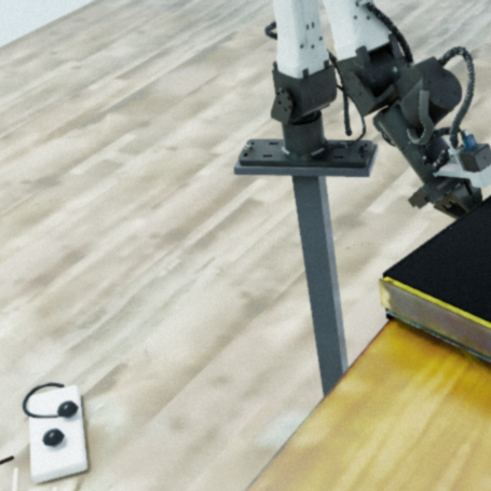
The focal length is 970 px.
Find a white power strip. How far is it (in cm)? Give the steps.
Location: (65, 436)
Endpoints: (30, 434), (83, 426)
Span in pixels = sqrt((83 - 30)^2 + (434 - 426)^2) = 54 px
Physical span: about 11.1 cm
Distance = focal length * physical span / span in pixels = 970 * 11.1 / 54 = 199.4 cm
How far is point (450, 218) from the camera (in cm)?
269.8
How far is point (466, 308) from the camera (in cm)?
104.9
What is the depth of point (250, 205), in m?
2.828
